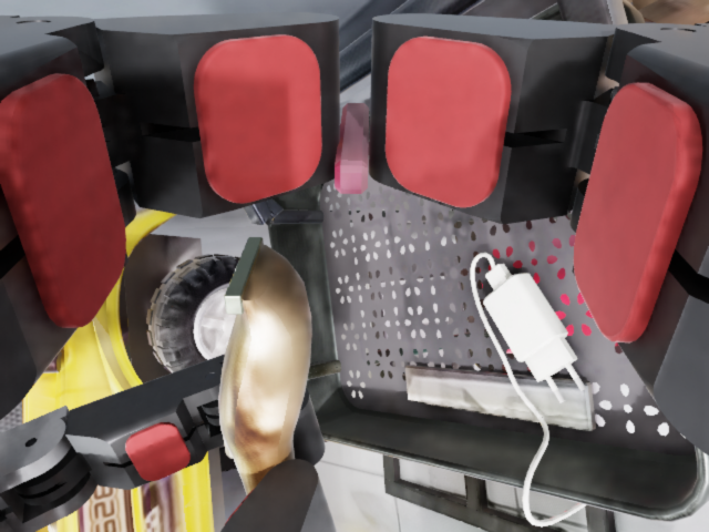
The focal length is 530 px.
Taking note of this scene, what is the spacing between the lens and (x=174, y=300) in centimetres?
58.5

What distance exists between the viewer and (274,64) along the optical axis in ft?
0.366

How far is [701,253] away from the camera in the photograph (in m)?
0.060

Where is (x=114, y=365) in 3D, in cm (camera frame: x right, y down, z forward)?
(-25.9, 10.7, 57.7)

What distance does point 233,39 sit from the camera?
0.106 meters

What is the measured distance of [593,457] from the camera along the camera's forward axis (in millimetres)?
330

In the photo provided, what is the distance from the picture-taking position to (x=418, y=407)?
46.9 cm

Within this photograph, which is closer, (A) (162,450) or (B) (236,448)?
(B) (236,448)

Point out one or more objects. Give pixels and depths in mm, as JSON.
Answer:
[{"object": "white charging cable", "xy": [502, 273], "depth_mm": 371}, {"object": "white charger block", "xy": [523, 310], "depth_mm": 353}, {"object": "pink bar", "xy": [351, 140], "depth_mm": 137}, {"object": "long flat greyish strip", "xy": [452, 387], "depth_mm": 425}]

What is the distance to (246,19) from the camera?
12.2 centimetres

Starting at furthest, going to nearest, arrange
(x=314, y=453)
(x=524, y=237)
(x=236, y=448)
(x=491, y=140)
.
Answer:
(x=524, y=237), (x=314, y=453), (x=236, y=448), (x=491, y=140)

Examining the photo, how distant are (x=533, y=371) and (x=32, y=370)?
33.3 centimetres

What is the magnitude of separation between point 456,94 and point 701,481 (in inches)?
9.06

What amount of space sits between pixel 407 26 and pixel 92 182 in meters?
0.072

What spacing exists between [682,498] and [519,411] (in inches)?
5.10

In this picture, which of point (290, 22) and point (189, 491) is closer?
point (290, 22)

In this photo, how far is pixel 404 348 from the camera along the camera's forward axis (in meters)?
0.478

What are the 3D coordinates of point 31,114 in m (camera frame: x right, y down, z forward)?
(-0.040, -0.019, 0.066)
